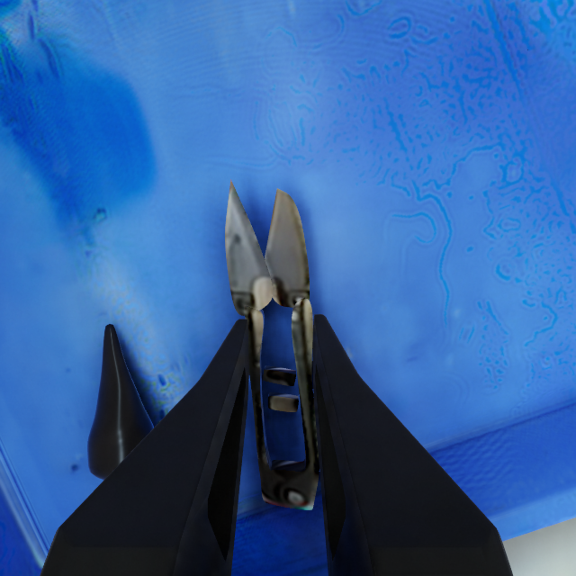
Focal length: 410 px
Tell me the distance between the spot at (x=537, y=554) and the snips at (x=245, y=264). Use centimeters. Reply in plain English. The distance from the spot at (x=537, y=554) to the snips at (x=245, y=264) is 16.0 cm.
Is the spot at (x=99, y=115) more remote from the camera than the spot at (x=382, y=445)? True or false? True
distance from the spot at (x=382, y=473) to the spot at (x=99, y=115) in centimeters? Reply in plain English. Between the spot at (x=382, y=473) and the spot at (x=99, y=115), the distance is 14.2 cm.
What's the camera's distance to the snips at (x=245, y=264) in centimeters? Reply in plain English. The snips at (x=245, y=264) appear at a camera distance of 12.9 cm.
The spot at (x=329, y=228) from the spot at (x=246, y=531), distance in centimeters? Reply in plain English. A straight line from the spot at (x=329, y=228) to the spot at (x=246, y=531) would be 11.4 cm long.
Could you check which is nearer to the camera, the spot at (x=382, y=473) or the spot at (x=144, y=292)? Reply in plain English. Of the two, the spot at (x=382, y=473) and the spot at (x=144, y=292), the one nearest the camera is the spot at (x=382, y=473).
How much distance separates the camera from the spot at (x=329, y=228) in centimeters? Reply in plain English. The scene depth at the spot at (x=329, y=228) is 14.4 cm.
From the camera, how far is the spot at (x=246, y=531) in centimeters? Reply in plain English. The distance from the camera to the spot at (x=246, y=531) comes out to 14.9 cm.
